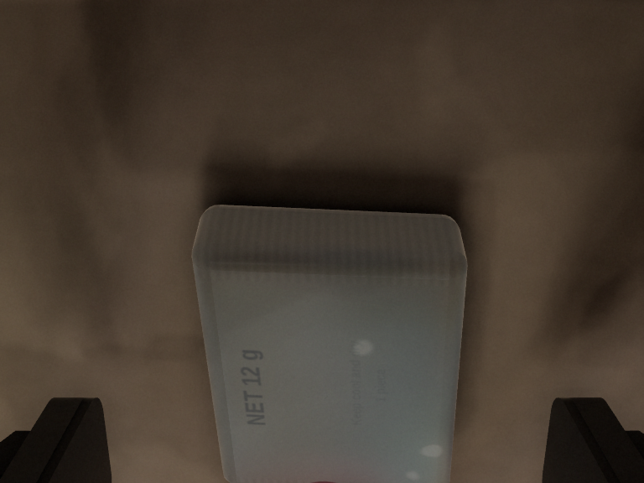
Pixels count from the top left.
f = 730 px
- L/R of the surface at (x=605, y=226) w.r.t. gripper: right
- remaining stroke from the gripper tips to the surface at (x=97, y=336): 0.014 m
- up/down move to align with the surface at (x=97, y=336) (tool frame): 0.011 m up
- the surface at (x=605, y=226) distance to camera: 0.115 m
